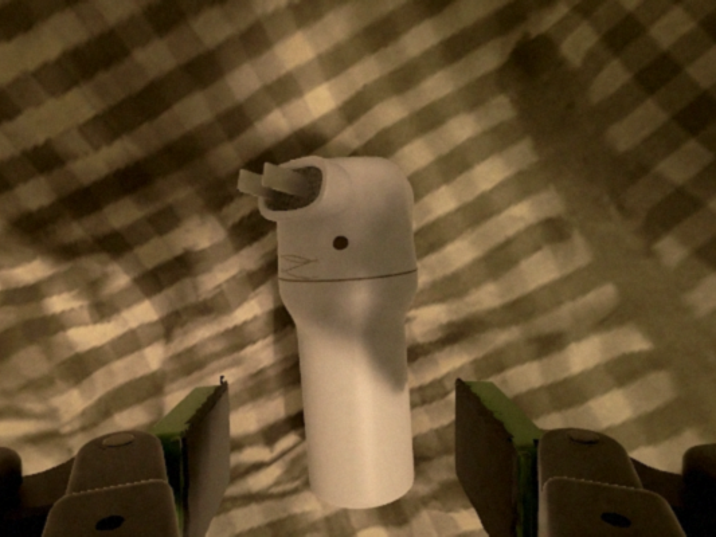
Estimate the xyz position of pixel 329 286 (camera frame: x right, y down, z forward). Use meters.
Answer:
(-0.008, 0.005, 0.133)

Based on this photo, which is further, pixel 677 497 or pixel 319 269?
pixel 319 269

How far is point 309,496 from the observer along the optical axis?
0.179 m

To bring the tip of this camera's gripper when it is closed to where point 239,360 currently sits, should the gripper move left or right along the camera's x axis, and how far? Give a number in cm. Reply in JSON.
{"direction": "left", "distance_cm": 4.4}

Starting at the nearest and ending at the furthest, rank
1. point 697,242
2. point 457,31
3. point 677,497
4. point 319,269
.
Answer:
1. point 677,497
2. point 319,269
3. point 697,242
4. point 457,31

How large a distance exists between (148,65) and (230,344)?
0.349 feet

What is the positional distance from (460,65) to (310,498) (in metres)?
0.169

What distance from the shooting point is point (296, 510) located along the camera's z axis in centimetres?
17.8

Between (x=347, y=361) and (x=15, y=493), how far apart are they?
0.086 m

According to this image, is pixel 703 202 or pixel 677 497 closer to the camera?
pixel 677 497

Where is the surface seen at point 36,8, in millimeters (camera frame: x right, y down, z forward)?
(-100, -81, 145)

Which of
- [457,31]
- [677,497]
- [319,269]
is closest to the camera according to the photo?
[677,497]

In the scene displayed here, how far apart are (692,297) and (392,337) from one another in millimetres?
95

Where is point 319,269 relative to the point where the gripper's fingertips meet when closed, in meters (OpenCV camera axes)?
(-0.007, -0.037, 0.012)

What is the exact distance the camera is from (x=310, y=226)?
13.4cm

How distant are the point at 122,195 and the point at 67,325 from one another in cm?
5.8

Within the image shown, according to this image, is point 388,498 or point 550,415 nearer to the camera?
point 388,498

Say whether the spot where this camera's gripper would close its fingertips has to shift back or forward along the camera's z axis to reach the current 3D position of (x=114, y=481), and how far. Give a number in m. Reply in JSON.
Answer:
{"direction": "back", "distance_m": 0.063}

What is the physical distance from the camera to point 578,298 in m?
0.169

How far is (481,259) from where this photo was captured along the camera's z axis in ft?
0.577

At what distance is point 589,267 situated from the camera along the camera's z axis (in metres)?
0.168

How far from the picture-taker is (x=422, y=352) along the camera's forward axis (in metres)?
0.177

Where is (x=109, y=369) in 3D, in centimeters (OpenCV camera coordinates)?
(-9.9, 4.1, 18.8)

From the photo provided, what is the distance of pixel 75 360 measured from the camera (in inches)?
7.30

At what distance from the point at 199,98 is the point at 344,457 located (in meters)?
0.128

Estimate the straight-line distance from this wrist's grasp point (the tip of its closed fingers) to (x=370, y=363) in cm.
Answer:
2.2

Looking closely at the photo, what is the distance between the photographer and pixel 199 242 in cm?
18.8
